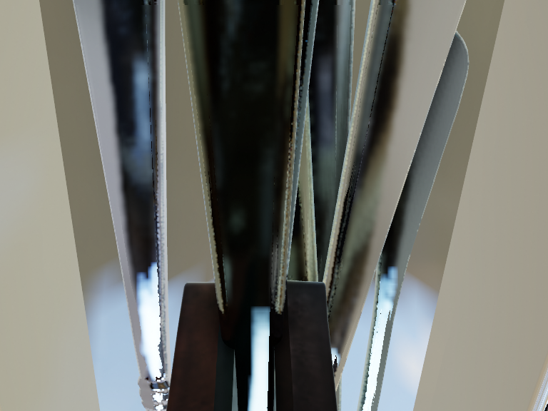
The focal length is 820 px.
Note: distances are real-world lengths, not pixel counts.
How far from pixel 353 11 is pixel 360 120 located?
1.5 centimetres

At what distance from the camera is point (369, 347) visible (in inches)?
6.03

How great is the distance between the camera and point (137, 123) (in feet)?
0.40

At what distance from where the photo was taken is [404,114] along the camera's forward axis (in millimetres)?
118

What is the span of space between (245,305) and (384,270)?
0.176 feet

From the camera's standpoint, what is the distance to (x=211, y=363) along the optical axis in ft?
0.32

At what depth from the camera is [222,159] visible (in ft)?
0.27

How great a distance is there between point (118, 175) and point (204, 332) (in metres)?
0.04

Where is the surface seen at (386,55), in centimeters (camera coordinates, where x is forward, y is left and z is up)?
(11.3, -1.5, 2.1)

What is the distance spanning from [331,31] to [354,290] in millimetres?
42

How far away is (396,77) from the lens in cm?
11.5

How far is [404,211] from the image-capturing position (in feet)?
0.45

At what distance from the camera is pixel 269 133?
0.08 meters

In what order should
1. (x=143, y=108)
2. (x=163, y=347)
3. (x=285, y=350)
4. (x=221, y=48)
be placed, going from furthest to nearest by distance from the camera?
(x=163, y=347), (x=143, y=108), (x=285, y=350), (x=221, y=48)

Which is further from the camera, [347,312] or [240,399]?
[347,312]

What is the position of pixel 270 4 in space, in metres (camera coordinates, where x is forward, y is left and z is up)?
(0.074, 0.000, 0.018)

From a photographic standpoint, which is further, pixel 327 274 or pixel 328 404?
pixel 327 274
